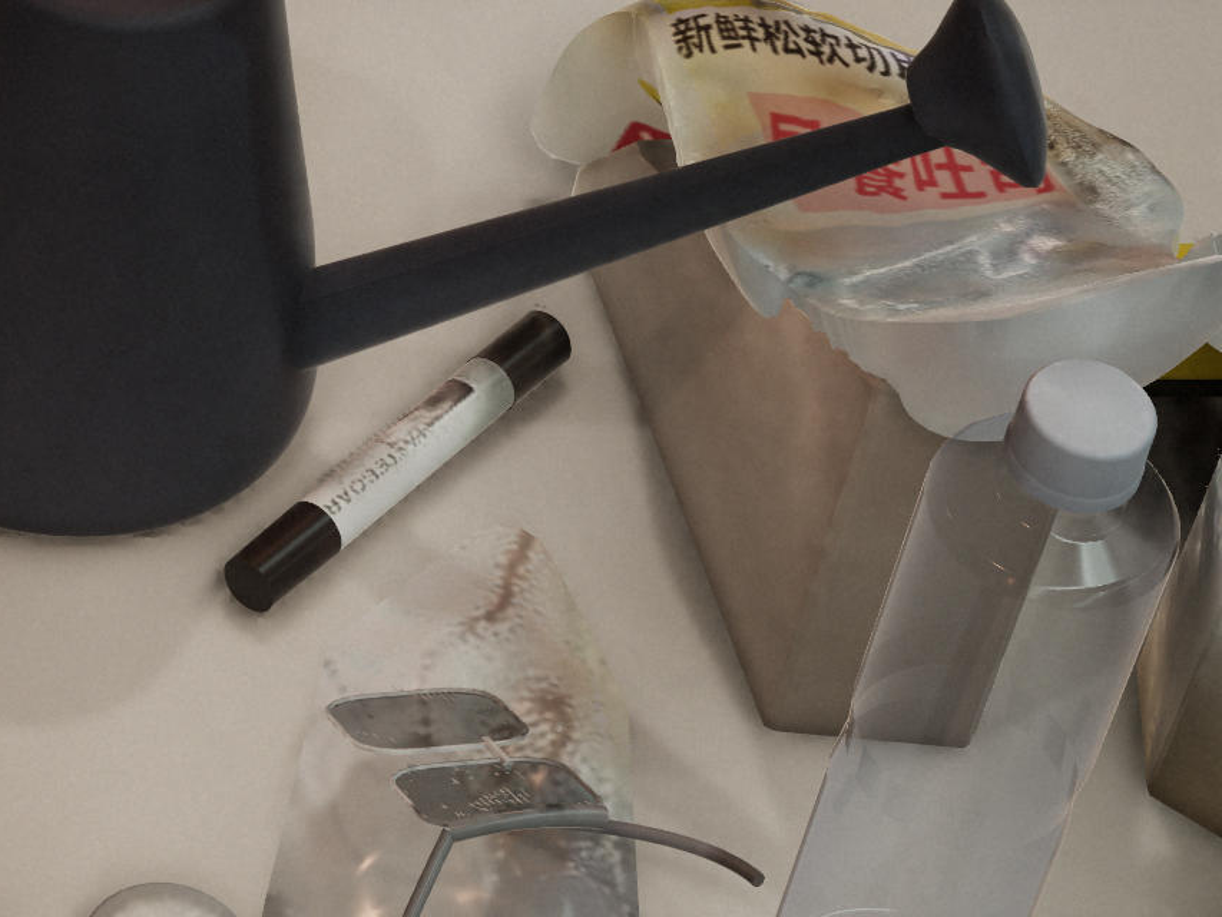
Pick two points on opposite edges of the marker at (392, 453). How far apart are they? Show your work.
Physical size ≈ 1.9 cm
Edge pixels: (373, 431), (418, 484)
Size in the image = sqrt((418 - 373)^2 + (484 - 431)^2) = 70 px
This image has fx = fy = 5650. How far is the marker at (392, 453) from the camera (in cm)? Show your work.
Depth = focal length * physical size / size in the image = 5650 * 1.9 / 70 = 153.4 cm
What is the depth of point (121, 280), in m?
1.471
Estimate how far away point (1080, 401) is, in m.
1.305
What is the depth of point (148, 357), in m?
1.490
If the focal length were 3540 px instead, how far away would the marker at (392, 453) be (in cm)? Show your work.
Depth = focal length * physical size / size in the image = 3540 * 1.9 / 70 = 96.1 cm
